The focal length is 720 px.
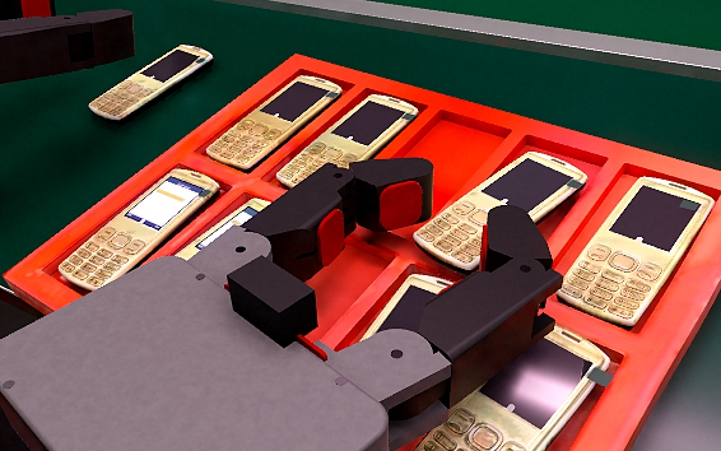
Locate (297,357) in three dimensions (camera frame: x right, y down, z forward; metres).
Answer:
(-0.030, 0.062, 0.336)

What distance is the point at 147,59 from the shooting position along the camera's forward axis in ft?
2.671

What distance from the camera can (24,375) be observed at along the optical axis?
1.090ft

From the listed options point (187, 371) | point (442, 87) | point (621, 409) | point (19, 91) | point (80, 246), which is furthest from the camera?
point (19, 91)

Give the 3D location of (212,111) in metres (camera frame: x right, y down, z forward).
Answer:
(-0.146, -0.112, 0.713)

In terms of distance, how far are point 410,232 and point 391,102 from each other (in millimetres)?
153

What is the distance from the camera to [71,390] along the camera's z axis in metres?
0.324

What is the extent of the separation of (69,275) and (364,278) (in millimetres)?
219

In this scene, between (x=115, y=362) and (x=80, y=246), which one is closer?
(x=115, y=362)

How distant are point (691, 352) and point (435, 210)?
0.662ft

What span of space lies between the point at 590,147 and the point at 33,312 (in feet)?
1.495

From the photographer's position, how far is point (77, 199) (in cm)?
64.1

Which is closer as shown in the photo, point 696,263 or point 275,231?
point 275,231

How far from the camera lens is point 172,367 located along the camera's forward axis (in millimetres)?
333

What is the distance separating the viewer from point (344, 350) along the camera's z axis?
1.120 feet

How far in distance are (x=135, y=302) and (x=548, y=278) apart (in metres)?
0.217

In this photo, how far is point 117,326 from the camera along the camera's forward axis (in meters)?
0.357

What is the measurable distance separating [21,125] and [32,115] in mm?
18

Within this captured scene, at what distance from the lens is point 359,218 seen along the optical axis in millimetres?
490

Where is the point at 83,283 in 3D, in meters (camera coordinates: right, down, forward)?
(-0.201, 0.042, 0.522)

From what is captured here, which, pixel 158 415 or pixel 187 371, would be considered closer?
pixel 158 415

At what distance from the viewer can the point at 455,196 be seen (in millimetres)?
532

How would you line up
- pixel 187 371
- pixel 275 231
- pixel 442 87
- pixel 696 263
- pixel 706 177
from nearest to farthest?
pixel 187 371 → pixel 275 231 → pixel 696 263 → pixel 706 177 → pixel 442 87
